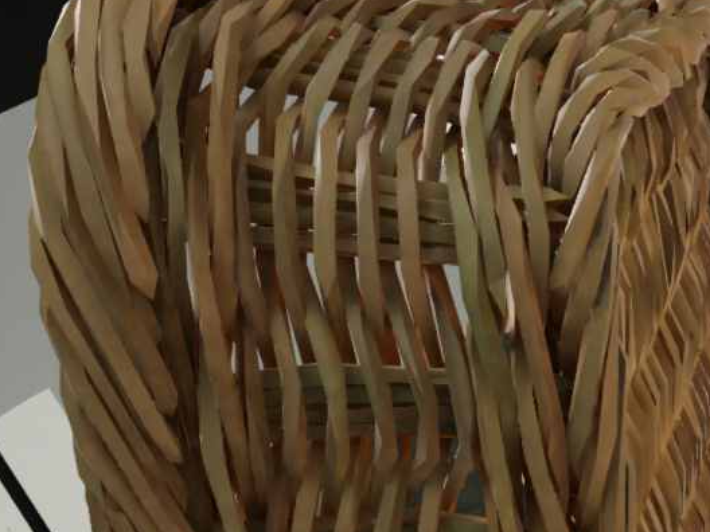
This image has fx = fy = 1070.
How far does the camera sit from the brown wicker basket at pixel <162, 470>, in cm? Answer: 13.7
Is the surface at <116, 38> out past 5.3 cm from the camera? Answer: yes
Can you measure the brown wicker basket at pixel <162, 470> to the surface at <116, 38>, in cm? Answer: 5.4
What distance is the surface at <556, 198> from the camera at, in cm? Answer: 12.8
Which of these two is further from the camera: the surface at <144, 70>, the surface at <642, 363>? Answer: surface at <642, 363>
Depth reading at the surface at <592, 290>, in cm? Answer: 12.7
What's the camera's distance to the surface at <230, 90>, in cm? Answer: 13.2
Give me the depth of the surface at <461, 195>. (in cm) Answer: 12.9
